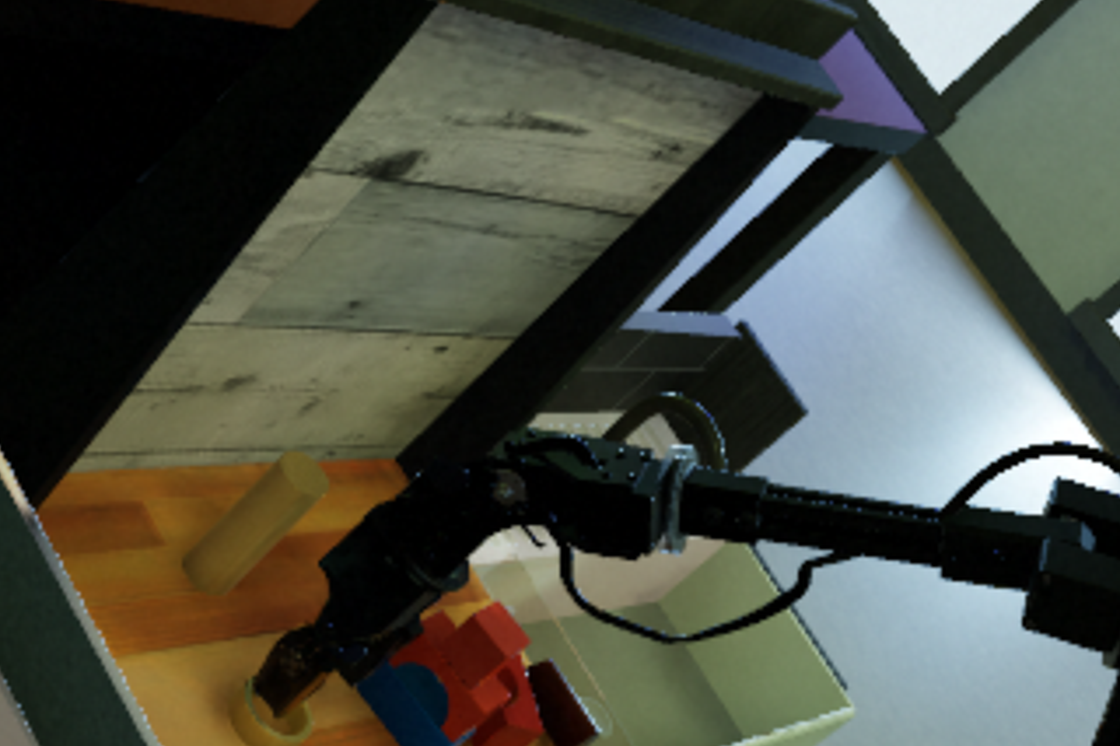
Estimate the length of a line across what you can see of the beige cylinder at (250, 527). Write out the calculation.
Real size ≈ 9.3 cm
Opposite edges: (194, 584), (316, 462)
Apparent size = sqrt((316 - 194)^2 + (584 - 462)^2) = 173 px
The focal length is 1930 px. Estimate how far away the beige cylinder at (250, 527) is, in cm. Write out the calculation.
Depth = focal length * real size / apparent size = 1930 * 9.3 / 173 = 103.8 cm
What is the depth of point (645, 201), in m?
1.09
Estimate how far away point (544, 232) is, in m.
1.05
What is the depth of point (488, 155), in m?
0.95
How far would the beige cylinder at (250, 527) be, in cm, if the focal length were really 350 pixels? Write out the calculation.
Depth = focal length * real size / apparent size = 350 * 9.3 / 173 = 18.8 cm
